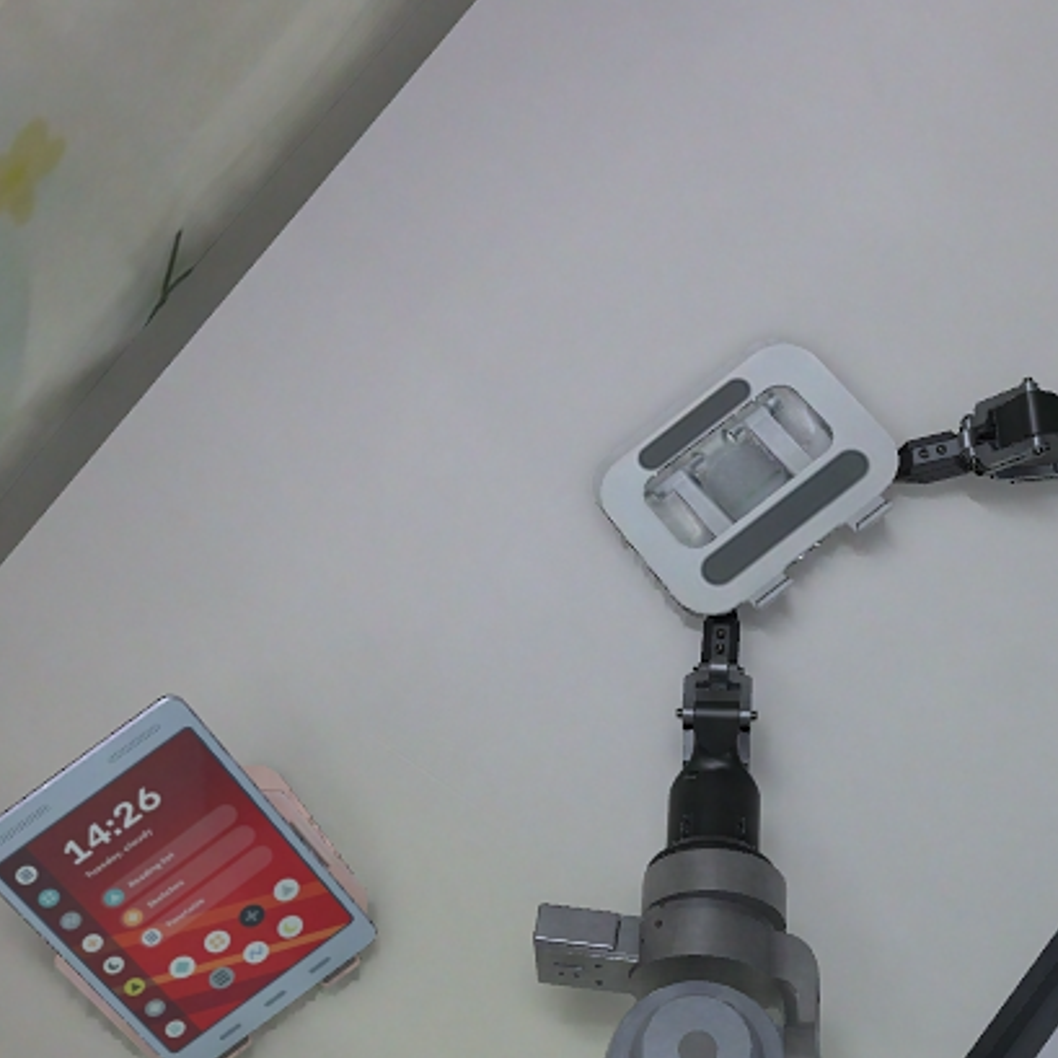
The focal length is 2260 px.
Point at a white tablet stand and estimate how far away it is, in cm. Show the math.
Position in the image: (774, 425)
Edges: (645, 563), (856, 400)
Span in pixels = sqrt((856 - 645)^2 + (563 - 400)^2) = 267 px
Physical span ≈ 15.3 cm
Distance from the camera = focal length * physical span / span in pixels = 2260 * 15.3 / 267 = 129.5 cm
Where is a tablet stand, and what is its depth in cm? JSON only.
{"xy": [311, 836], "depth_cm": 120.9}
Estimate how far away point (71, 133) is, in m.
1.201
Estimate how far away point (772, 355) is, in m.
1.307
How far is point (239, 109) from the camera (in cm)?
130.8
